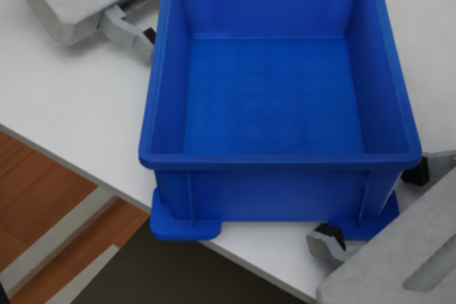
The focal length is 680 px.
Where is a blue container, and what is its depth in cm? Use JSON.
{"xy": [249, 72], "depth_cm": 55.0}
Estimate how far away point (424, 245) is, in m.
0.36
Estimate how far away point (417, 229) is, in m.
0.37
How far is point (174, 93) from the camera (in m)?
0.48
